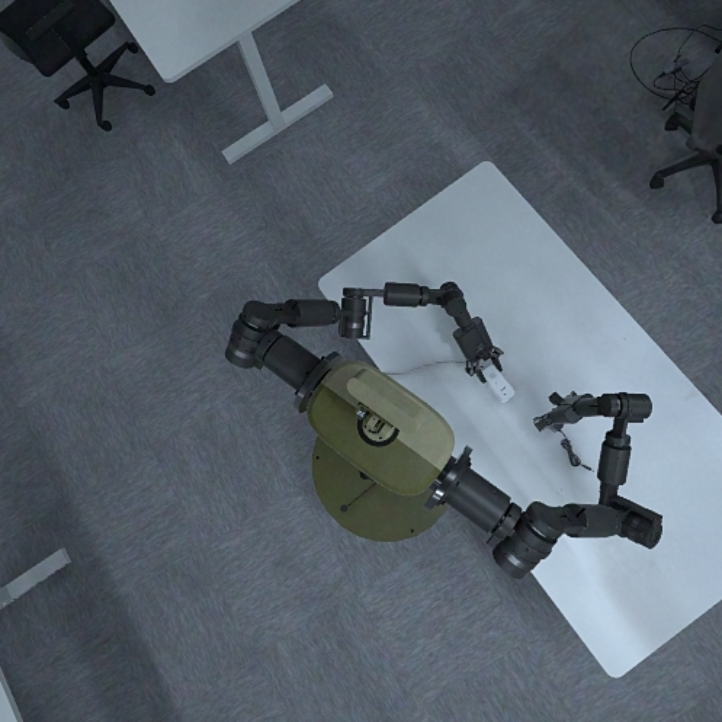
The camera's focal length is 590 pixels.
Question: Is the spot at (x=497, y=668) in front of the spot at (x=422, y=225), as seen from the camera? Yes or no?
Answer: No.

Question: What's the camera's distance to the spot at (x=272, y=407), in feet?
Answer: That's 8.9ft.

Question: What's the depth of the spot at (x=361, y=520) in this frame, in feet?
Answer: About 7.4ft.

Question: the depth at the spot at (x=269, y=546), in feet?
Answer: 8.5ft, roughly.

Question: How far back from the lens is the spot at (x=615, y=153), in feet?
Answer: The depth is 9.2ft.

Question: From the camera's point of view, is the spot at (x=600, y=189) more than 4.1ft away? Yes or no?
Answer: Yes.

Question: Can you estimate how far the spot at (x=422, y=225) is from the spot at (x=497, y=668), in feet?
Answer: I get 5.8ft.

